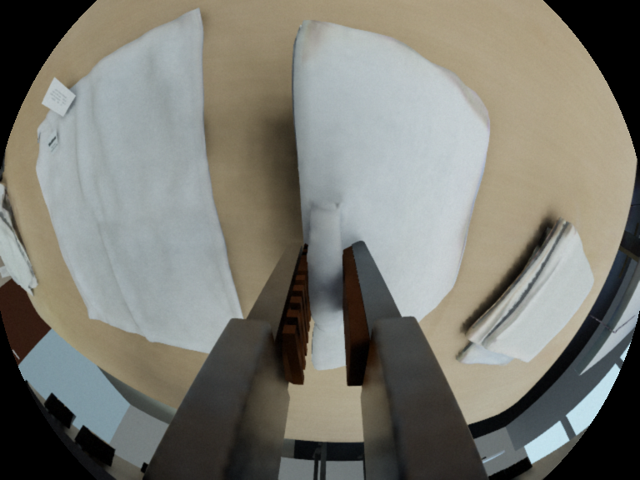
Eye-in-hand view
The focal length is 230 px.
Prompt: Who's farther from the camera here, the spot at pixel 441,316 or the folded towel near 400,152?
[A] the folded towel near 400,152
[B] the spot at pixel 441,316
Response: B

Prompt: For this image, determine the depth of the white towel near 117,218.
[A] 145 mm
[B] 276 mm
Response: A

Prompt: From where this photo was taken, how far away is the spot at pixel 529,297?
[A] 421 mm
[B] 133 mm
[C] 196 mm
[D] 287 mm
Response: B

